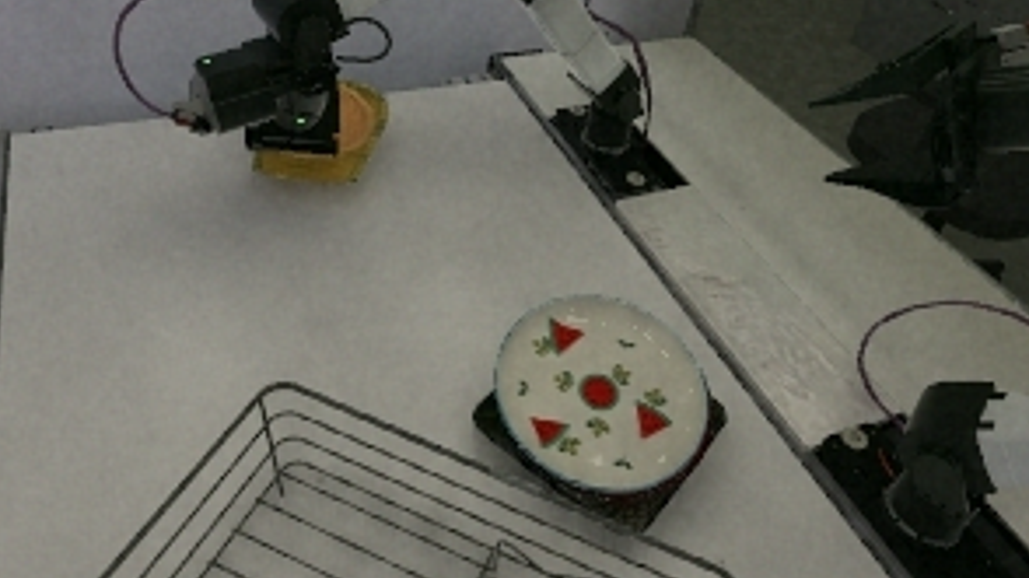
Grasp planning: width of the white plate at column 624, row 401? 0.202 m
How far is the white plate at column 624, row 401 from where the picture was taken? 0.770 m
